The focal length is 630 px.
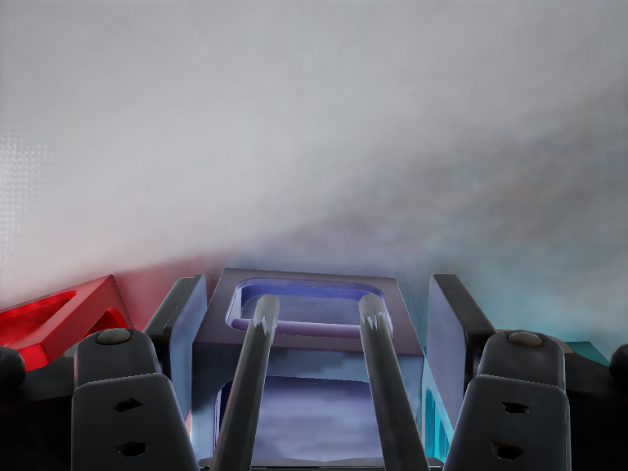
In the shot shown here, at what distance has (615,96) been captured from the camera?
153 mm

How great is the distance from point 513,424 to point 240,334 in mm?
68

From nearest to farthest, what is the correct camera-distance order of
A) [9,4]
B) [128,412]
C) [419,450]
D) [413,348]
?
[419,450] → [128,412] → [413,348] → [9,4]

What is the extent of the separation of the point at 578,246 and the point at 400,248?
0.151 ft

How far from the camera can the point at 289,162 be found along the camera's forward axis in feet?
0.513

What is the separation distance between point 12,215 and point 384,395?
0.138 m

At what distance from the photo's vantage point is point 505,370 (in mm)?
88

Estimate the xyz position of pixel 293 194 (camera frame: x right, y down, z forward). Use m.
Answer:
(-0.005, -0.010, 0.158)

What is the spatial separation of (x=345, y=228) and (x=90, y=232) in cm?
6.5

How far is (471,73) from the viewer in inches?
5.96

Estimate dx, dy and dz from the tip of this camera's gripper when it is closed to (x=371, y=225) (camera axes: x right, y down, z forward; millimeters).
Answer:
(14, -21, 12)

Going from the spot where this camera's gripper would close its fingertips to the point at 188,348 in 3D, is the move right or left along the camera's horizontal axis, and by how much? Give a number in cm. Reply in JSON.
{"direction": "left", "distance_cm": 2.5}

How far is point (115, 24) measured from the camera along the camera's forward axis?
14.9 centimetres

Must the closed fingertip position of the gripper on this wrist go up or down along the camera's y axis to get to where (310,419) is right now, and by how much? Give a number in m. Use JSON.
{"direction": "down", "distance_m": 0.020}

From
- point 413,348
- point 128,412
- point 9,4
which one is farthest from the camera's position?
point 9,4

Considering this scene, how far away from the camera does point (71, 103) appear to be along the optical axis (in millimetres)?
153

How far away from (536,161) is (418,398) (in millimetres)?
70

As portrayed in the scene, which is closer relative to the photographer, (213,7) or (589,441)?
(589,441)

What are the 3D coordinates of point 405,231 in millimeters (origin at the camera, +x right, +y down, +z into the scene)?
(23, -1, 161)

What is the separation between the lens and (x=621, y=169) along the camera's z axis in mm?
157

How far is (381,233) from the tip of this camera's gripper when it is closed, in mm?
28

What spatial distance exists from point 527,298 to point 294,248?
2.47 inches

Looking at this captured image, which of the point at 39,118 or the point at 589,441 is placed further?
the point at 39,118

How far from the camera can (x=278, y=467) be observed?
0.235ft

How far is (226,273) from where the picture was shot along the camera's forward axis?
158 millimetres

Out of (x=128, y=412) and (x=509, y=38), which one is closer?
(x=128, y=412)

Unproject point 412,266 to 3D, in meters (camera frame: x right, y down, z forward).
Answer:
(0.026, 0.008, 0.163)
